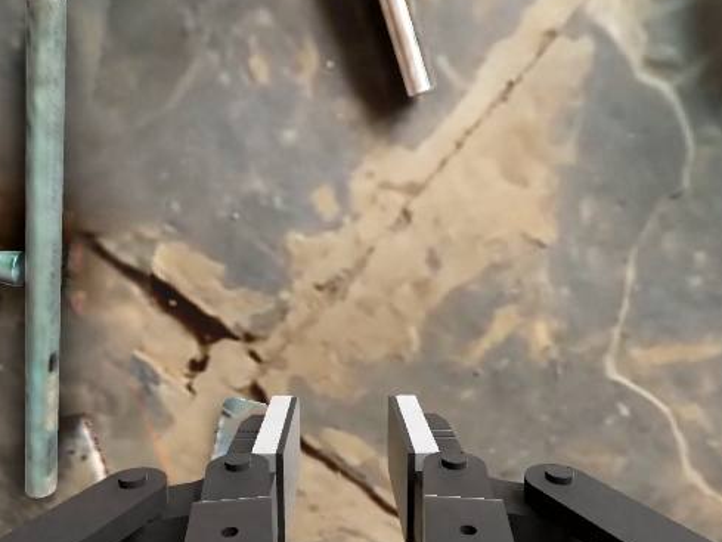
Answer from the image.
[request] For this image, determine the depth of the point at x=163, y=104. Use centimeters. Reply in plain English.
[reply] In camera coordinates, the point at x=163, y=104 has a depth of 21 centimeters.
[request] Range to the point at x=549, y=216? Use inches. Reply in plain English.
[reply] Seen from the camera, the point at x=549, y=216 lies at a depth of 9 inches.
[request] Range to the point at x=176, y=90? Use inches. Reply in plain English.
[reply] From the lens, the point at x=176, y=90 is about 8 inches away.
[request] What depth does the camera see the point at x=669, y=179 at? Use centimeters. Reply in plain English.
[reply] The point at x=669, y=179 has a depth from the camera of 23 centimeters.
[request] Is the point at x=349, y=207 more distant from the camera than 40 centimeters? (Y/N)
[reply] N
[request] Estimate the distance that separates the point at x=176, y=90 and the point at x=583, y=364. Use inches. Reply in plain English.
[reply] Straight-line distance, the point at x=176, y=90 to the point at x=583, y=364: 8 inches.
